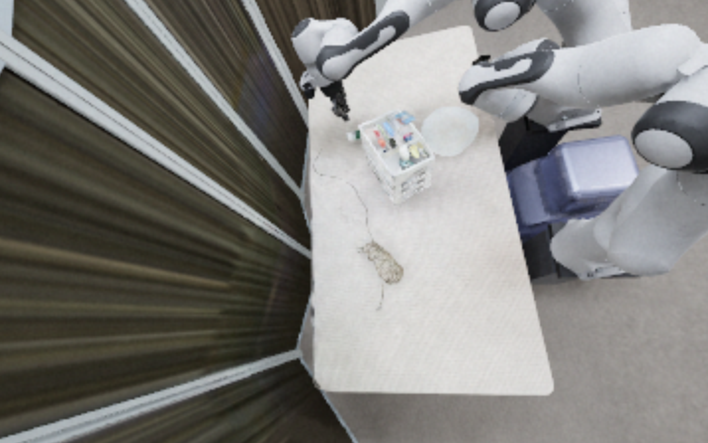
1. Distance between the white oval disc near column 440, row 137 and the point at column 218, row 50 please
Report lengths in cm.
Straight-line distance, the white oval disc near column 440, row 137 to the point at column 218, row 50: 85.7 cm.
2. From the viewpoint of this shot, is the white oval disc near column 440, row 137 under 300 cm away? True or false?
true
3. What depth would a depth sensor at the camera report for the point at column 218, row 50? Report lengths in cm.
The point at column 218, row 50 sits 108.3 cm from the camera.
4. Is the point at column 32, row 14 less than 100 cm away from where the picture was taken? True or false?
true
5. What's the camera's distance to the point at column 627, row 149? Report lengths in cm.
The point at column 627, row 149 is at a depth of 114.1 cm.
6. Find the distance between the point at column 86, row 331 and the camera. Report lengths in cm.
The camera depth at the point at column 86, row 331 is 52.8 cm.
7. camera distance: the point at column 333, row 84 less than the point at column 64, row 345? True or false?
false
